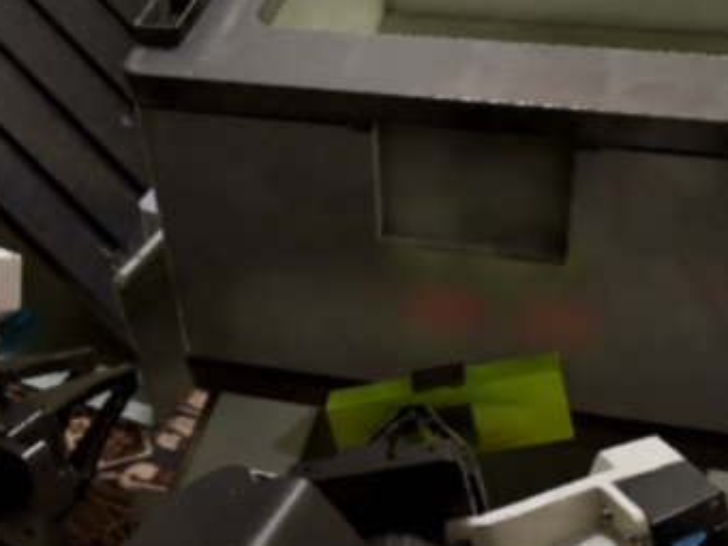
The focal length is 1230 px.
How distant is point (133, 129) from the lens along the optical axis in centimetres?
94.4

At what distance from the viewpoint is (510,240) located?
537mm

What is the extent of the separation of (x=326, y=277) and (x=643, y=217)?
0.482 ft

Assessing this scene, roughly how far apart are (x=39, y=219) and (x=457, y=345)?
404 mm

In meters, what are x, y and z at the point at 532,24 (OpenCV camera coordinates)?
(0.115, -0.171, 0.859)

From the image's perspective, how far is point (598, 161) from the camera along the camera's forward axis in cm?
49.2

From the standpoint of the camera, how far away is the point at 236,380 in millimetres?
625

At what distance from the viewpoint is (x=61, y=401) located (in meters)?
0.550

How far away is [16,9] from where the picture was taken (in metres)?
0.915

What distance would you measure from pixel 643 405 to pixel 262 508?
298mm

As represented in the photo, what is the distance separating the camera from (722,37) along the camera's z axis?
0.832m

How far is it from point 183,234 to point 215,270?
24 mm

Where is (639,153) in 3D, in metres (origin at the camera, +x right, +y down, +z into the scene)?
(0.106, -0.046, 0.485)

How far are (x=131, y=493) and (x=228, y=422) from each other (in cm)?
18.9

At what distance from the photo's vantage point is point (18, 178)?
86.5 cm

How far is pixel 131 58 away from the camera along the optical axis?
1.721ft

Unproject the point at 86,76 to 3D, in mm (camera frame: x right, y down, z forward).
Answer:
(-212, -151, 934)
